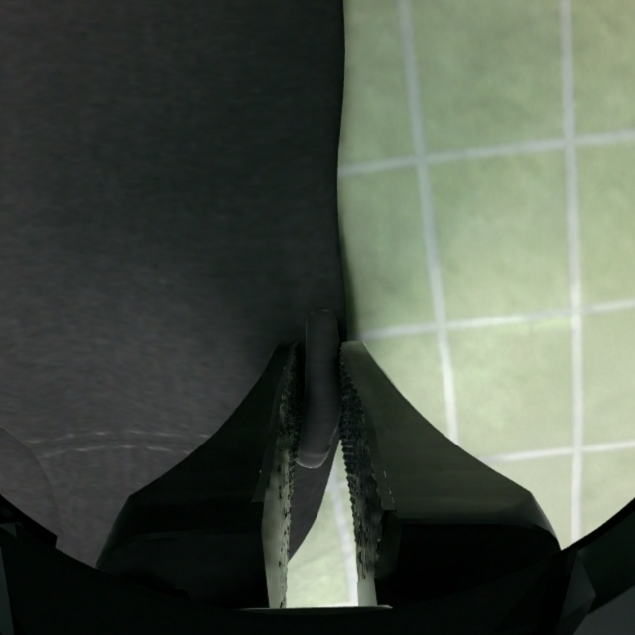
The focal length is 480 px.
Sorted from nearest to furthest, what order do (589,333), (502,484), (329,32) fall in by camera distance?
1. (502,484)
2. (329,32)
3. (589,333)

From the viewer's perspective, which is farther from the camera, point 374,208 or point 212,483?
point 374,208

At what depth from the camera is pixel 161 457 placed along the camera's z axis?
144 millimetres

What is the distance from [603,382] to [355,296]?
8.0cm

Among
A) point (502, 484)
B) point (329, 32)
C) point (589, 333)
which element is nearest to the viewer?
point (502, 484)

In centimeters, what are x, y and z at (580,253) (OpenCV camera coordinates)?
(7.4, -1.8, 13.6)

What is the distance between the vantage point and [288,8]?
0.117 metres

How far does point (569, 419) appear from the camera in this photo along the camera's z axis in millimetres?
148

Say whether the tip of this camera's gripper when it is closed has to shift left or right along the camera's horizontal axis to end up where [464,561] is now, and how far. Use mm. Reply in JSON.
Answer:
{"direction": "right", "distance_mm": 19}

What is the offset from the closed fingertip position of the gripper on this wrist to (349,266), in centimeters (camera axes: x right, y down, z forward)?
(0.8, -2.8, 0.4)

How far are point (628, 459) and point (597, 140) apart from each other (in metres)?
0.097

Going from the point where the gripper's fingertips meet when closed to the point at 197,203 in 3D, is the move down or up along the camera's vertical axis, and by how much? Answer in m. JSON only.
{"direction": "up", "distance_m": 0.044}

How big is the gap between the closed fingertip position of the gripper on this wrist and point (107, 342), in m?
0.061

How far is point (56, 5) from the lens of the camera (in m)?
0.115

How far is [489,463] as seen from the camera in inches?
5.99

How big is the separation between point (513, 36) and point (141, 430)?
148 mm

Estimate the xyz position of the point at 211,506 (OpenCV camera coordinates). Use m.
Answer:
(-0.014, 0.025, 0.064)

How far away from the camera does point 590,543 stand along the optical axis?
0.015m

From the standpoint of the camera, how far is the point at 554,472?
0.153 m

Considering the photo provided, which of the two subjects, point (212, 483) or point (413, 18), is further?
point (413, 18)

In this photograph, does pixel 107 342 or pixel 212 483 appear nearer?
pixel 212 483

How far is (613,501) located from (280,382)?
0.404 ft

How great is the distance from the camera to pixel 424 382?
146 millimetres

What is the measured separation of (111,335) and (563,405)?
0.443 ft

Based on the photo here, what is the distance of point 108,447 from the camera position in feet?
0.474

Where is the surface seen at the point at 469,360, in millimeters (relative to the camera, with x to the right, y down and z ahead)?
(45, 13, 144)

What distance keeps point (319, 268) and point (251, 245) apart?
1.9cm
